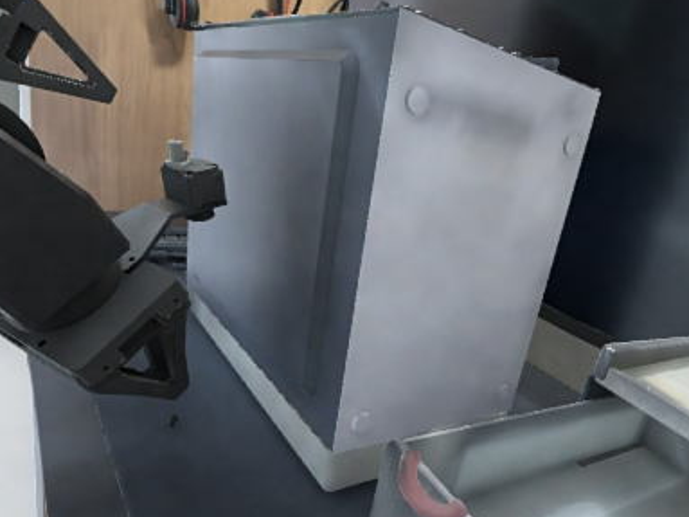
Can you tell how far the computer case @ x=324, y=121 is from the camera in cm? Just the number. 31.5
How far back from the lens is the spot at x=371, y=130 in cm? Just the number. 28.4
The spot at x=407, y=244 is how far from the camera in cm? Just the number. 30.0
